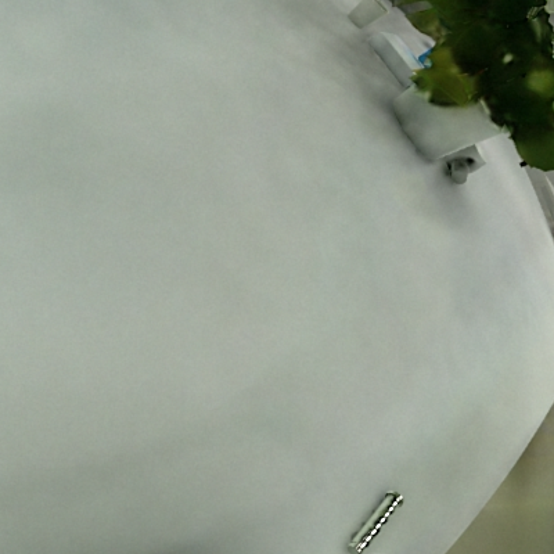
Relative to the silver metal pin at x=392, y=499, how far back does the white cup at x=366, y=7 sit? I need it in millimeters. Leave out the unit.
337

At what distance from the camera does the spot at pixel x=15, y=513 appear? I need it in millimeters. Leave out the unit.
120

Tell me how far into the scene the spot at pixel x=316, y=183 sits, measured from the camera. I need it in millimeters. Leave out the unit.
336

